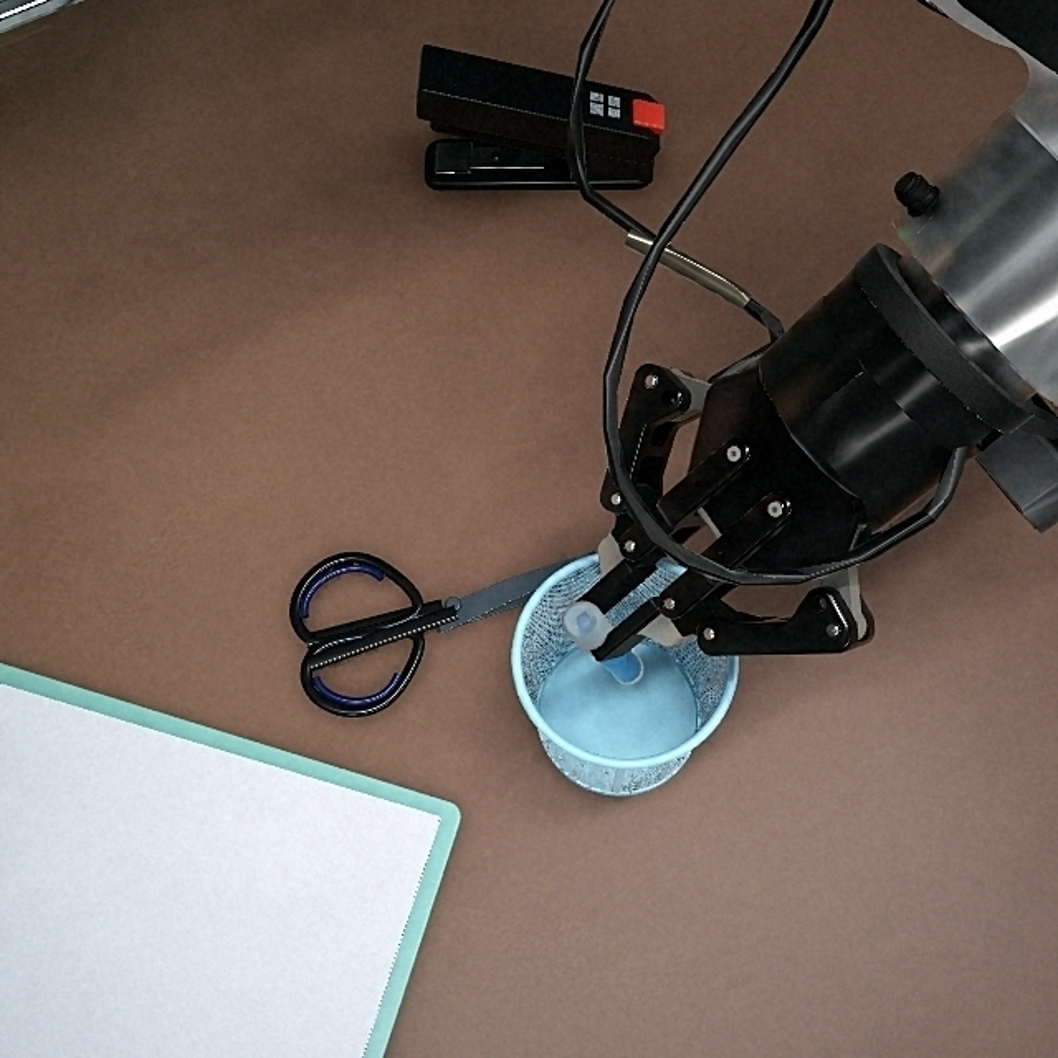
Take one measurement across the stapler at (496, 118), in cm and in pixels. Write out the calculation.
Actual size ≈ 7.6 cm
Edges: (496, 59), (498, 190)
Apparent size = sqrt((498 - 496)^2 + (190 - 59)^2) = 131 px
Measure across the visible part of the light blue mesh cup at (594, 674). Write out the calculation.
Actual size ≈ 9.0 cm
Edges: (519, 619), (694, 747)
Apparent size = sqrt((694 - 519)^2 + (747 - 619)^2) = 217 px
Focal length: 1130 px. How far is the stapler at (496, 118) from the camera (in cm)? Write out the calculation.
Distance = focal length * actual size / apparent size = 1130 * 7.6 / 131 = 65.6 cm
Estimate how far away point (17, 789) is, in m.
0.55
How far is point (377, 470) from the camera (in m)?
0.62
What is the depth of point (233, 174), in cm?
71.5
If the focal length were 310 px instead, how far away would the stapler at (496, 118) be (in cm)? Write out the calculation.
Distance = focal length * actual size / apparent size = 310 * 7.6 / 131 = 18.0 cm
